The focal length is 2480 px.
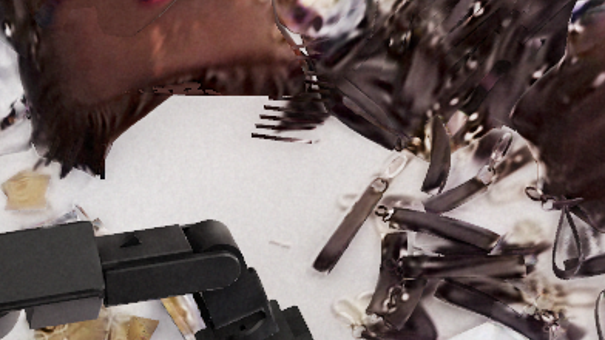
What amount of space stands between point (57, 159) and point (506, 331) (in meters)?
0.603

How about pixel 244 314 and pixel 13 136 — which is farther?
pixel 13 136

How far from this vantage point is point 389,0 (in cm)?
317.9

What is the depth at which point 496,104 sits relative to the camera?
10.127 feet

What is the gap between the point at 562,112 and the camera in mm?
3037

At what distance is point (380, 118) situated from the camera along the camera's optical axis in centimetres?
309.4

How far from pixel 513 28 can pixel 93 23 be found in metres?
0.525

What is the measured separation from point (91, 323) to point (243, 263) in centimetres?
34.4

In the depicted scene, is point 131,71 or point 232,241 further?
point 131,71

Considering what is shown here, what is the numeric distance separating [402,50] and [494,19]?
0.405 feet

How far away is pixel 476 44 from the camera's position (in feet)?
10.218

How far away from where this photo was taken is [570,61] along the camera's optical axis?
119.61 inches

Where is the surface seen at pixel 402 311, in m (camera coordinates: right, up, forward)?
(0.118, -0.168, 2.952)

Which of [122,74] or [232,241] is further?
[122,74]

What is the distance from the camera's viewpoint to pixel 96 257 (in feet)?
8.608

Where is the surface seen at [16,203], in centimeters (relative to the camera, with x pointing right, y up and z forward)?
(-35.3, -4.1, 306.0)

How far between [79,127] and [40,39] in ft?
0.430

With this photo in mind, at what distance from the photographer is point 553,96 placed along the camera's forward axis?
3.044 meters

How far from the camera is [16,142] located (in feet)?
10.126

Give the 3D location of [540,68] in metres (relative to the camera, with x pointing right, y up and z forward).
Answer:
(0.298, 0.126, 3.100)

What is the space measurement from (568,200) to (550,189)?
0.031 m
